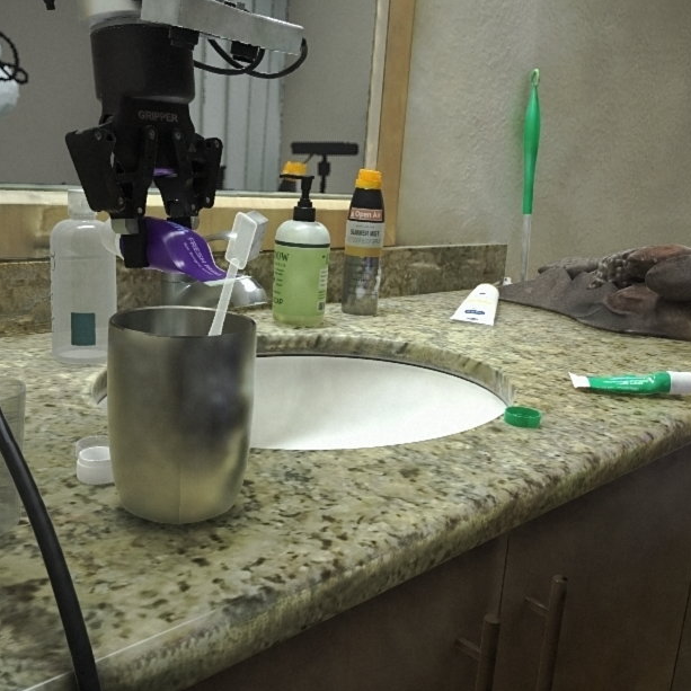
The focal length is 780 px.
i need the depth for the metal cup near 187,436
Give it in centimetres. Approximately 41.3 cm.
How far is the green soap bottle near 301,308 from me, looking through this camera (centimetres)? The camera is 95.6 cm from the green soap bottle near 301,308.
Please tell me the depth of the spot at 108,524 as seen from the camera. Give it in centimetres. Roughly 42.9 cm.
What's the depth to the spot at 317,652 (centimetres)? The camera is 45.2 cm from the spot at 317,652.
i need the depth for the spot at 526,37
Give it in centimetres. 136.9 cm or so.
